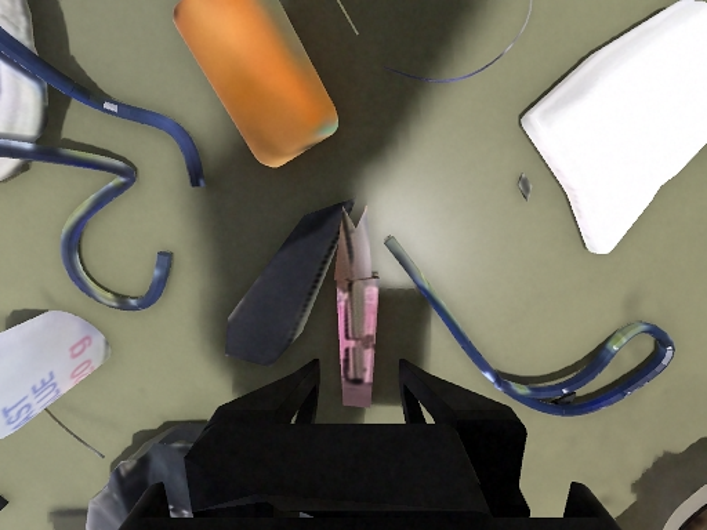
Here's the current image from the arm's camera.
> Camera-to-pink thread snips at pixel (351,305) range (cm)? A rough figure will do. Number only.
14
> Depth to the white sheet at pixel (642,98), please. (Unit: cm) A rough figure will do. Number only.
12
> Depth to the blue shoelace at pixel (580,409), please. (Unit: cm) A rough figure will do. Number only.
16
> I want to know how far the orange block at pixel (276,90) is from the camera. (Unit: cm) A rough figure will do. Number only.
11
